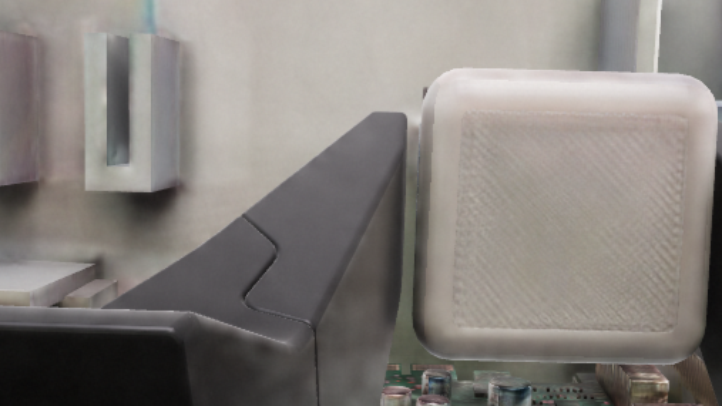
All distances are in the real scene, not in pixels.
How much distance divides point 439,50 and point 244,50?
0.048 m

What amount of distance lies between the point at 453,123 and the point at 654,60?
4.31 inches

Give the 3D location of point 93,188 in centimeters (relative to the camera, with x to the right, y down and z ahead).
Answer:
(-6.0, -0.3, 21.0)

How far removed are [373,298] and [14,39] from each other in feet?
0.544

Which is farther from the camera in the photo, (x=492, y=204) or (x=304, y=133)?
(x=304, y=133)

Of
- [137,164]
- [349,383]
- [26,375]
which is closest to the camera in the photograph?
[26,375]

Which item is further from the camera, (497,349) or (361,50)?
(361,50)

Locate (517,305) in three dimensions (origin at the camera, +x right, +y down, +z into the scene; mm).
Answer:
(15, 10, 91)

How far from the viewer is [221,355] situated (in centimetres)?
4.2

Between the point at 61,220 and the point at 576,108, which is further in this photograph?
the point at 61,220

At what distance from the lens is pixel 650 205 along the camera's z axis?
0.089 meters

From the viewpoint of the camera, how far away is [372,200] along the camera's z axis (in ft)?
0.266

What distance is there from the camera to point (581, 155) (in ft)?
0.293

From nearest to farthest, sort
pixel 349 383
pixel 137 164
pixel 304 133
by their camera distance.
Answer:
1. pixel 349 383
2. pixel 137 164
3. pixel 304 133

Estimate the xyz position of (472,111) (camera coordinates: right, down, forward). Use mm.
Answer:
(11, -9, 89)

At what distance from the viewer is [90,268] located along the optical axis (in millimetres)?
234

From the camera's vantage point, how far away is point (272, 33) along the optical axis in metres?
0.229

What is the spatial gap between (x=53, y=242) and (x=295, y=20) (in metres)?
0.083

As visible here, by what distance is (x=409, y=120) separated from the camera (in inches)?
9.03

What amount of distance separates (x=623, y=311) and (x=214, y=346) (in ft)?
0.193

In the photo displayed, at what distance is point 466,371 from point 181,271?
0.176 metres

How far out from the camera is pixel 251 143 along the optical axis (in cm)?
23.2

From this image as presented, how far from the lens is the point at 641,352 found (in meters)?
0.091
